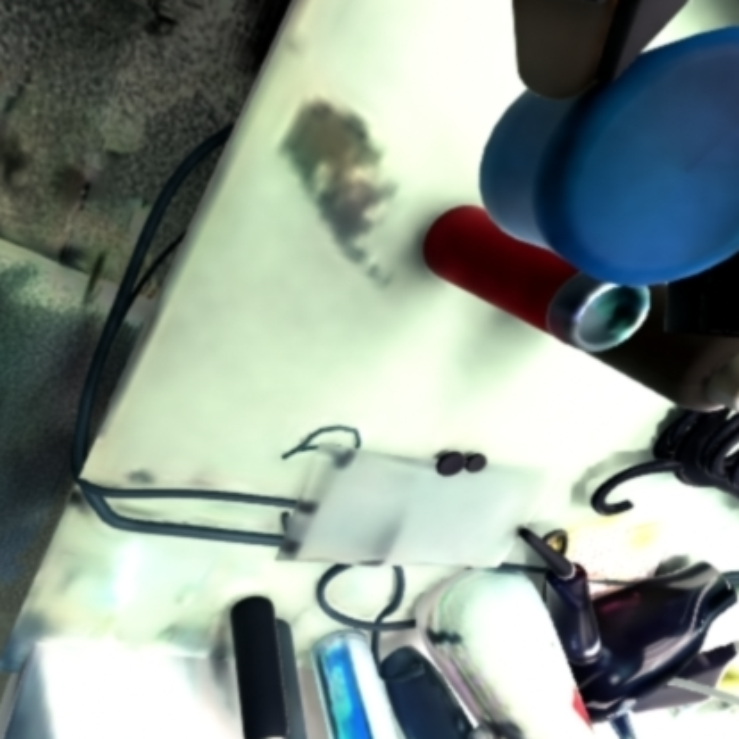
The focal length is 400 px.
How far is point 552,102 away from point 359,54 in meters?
0.10

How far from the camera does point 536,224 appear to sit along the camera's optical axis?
11.0cm

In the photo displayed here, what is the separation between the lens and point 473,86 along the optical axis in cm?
19.0

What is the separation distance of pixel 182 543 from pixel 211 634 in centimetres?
13.6

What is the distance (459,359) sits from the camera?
292 mm

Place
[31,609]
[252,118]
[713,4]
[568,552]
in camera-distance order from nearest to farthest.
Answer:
[252,118] → [713,4] → [31,609] → [568,552]

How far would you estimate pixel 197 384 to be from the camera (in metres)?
0.23

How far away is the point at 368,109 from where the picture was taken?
17.5 cm

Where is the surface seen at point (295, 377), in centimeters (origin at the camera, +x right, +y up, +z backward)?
(-5.3, -0.1, -25.0)

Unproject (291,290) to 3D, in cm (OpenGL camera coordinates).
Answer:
(-4.8, 4.7, -21.4)

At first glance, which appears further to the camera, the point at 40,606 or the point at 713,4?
the point at 40,606

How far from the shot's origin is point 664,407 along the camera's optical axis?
402mm

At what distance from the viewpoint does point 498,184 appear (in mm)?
119

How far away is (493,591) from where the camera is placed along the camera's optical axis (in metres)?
0.44

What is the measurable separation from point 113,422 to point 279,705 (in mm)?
242

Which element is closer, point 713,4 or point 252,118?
point 252,118

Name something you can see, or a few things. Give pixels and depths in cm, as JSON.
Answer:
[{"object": "flat grey rectangle", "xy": [481, 532], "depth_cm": 40.8}, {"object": "hair dryer", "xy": [648, 638], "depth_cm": 53.5}]

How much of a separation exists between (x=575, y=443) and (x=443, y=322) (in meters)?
0.18
